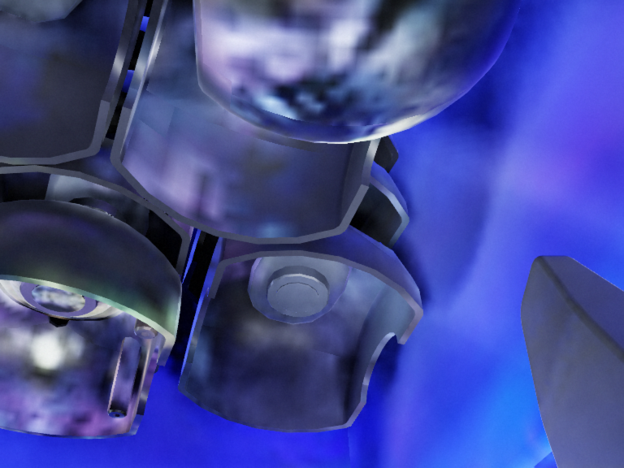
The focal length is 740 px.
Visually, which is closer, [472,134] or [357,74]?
[357,74]

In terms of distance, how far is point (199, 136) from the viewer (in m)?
0.190

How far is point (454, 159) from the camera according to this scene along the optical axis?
23.3 cm

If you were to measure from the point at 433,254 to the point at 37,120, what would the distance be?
0.122 meters

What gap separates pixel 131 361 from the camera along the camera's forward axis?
8.47 inches

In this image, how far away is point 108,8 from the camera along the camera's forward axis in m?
0.180

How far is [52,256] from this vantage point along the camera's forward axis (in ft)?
0.508

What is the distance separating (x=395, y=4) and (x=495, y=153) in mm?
104

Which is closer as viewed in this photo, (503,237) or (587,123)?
(587,123)

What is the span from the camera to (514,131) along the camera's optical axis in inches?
7.98

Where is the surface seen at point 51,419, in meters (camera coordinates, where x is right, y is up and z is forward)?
(-0.076, -0.054, 0.217)

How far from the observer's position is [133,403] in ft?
0.707

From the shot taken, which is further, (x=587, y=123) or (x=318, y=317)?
(x=318, y=317)

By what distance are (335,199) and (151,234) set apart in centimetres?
7.6

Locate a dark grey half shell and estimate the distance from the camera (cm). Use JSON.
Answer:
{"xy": [299, 372], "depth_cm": 25.6}

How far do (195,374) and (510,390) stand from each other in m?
0.105

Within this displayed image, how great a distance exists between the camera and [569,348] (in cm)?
7.6

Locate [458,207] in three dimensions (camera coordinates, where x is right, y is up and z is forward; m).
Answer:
(0.044, 0.008, 0.224)
